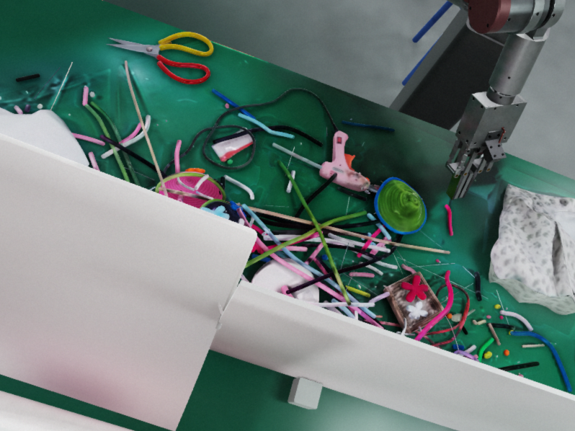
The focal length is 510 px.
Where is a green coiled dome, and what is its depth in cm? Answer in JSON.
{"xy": [399, 205], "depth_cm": 96.3}
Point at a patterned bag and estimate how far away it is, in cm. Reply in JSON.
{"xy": [540, 244], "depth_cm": 98.2}
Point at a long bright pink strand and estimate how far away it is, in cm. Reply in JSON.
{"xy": [450, 302], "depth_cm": 89.1}
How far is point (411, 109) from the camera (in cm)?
146.0
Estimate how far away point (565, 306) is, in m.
0.97
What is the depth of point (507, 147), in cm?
210.1
